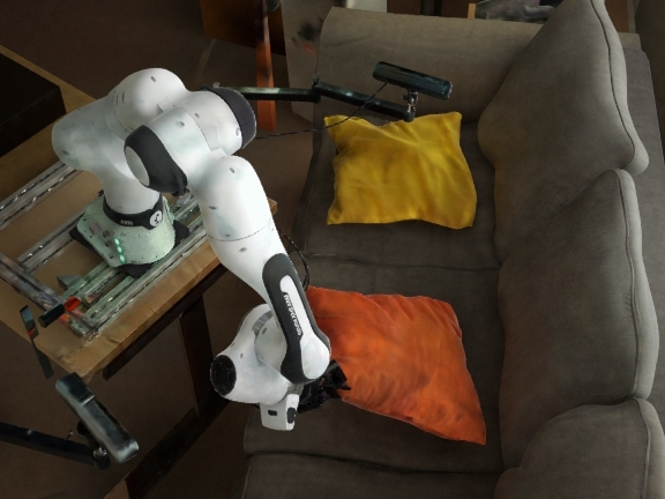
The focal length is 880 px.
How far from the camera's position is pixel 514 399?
1.897m

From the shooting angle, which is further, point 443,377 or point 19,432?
point 443,377

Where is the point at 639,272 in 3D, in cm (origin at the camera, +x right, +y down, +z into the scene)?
(60.5, 4.4, 173.9)

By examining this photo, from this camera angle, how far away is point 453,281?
90.26 inches

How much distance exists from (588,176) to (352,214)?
610 mm

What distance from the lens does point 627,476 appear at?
1481 millimetres

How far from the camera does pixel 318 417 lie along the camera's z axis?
2.010m

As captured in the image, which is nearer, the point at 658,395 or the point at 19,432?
the point at 19,432

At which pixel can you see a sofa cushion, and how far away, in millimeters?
[584, 295], 1770 millimeters

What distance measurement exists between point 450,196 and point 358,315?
55.3cm

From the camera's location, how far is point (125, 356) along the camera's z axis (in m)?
1.826

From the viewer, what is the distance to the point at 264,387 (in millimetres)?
1554

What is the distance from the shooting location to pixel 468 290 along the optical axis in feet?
7.429

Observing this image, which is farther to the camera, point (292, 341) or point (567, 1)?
point (567, 1)

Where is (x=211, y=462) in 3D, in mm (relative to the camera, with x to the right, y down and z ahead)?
(-345, 608, 2505)

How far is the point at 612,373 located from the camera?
5.368 ft

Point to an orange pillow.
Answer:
(409,355)

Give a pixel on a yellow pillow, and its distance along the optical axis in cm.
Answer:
[378, 192], 232.3 cm

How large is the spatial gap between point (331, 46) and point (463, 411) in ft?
3.867

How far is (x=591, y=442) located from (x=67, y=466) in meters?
1.564
